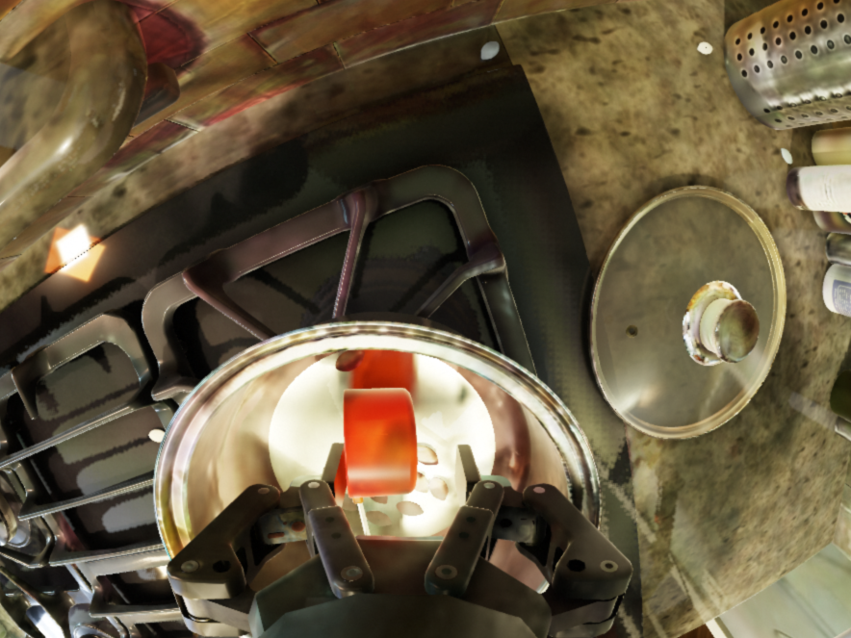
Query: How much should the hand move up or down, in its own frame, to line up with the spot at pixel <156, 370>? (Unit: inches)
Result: 0.9 inches up
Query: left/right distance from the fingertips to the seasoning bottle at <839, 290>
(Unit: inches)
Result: 14.8 inches to the right
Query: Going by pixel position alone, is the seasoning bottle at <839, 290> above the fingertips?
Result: yes
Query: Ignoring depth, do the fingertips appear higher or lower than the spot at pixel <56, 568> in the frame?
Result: higher
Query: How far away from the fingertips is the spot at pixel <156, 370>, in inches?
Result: about 7.0 inches
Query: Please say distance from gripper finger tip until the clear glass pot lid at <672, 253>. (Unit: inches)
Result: about 8.6 inches
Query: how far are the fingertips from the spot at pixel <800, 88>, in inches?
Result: about 13.7 inches
